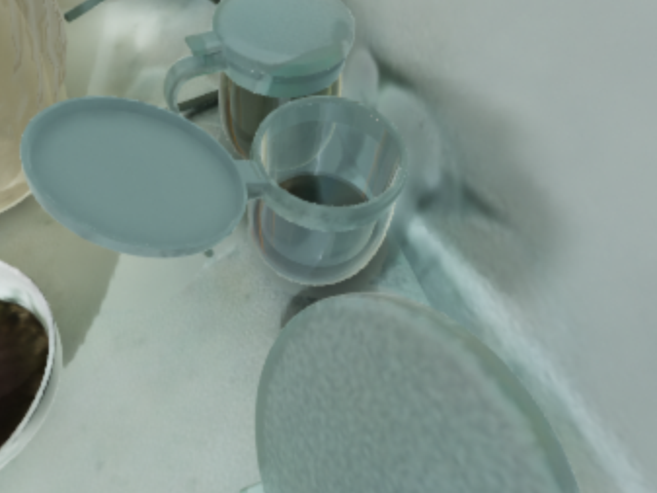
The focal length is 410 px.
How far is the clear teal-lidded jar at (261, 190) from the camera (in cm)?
16.9
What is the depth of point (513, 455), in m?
0.067
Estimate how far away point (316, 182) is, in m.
0.272
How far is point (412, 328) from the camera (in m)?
0.082
